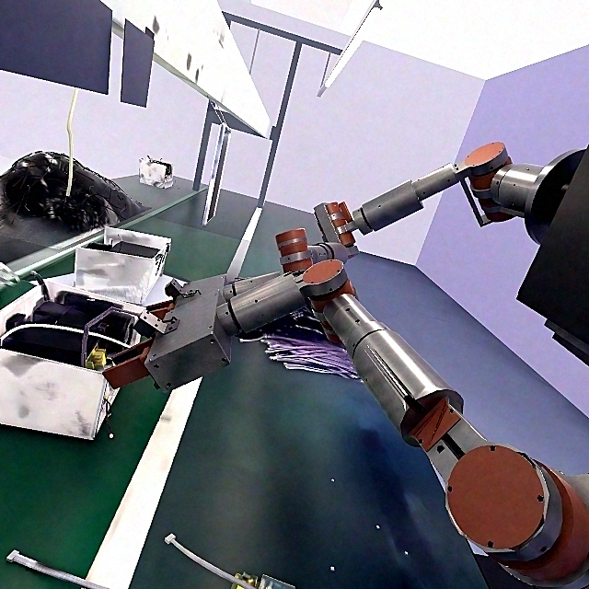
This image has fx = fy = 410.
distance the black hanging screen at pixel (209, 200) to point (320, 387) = 46 centimetres
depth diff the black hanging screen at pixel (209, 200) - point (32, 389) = 9 centimetres
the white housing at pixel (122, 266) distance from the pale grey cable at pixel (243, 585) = 73 centimetres
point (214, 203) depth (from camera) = 70 centimetres
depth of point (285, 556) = 48 centimetres
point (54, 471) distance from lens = 51 centimetres
